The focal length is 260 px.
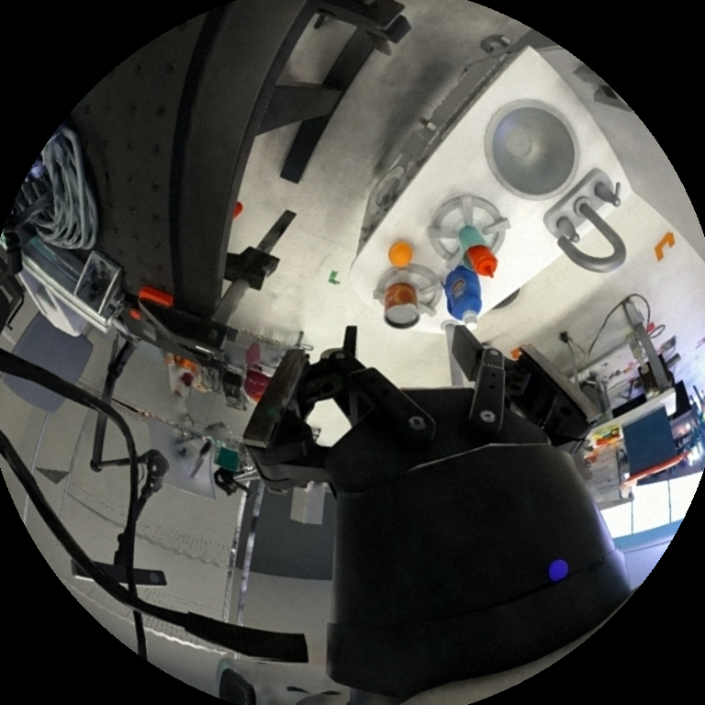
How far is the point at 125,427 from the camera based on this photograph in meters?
0.082

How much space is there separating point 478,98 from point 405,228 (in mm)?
245

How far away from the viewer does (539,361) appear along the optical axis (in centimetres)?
10.4

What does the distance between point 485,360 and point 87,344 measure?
1.440m

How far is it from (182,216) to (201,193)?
2.8 centimetres

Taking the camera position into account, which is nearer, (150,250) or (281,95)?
(150,250)

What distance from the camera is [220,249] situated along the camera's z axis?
158 mm

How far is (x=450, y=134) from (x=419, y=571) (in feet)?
1.330

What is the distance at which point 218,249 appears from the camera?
15.6 centimetres

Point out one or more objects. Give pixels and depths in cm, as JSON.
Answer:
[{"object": "food can", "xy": [397, 294], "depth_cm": 43.3}, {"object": "coiled grey cable", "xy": [93, 223], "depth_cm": 10.6}, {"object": "blue detergent bottle", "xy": [466, 283], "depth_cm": 38.6}, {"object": "faucet", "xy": [602, 266], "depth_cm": 18.8}, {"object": "blue box", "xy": [628, 429], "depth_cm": 66.7}, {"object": "sink bowl", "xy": [534, 169], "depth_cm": 26.8}]

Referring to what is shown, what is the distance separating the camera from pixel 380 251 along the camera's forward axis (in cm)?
42.7

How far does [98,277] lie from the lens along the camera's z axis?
15.6 cm

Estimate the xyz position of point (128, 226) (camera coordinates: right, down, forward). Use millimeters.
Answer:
(-169, -95, 122)

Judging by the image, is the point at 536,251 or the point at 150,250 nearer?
the point at 150,250

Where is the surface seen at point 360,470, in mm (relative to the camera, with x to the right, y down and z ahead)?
(2, 34, 69)

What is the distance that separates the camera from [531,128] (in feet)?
0.707

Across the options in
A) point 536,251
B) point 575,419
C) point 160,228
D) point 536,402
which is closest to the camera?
point 575,419

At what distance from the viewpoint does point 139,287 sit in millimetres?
180
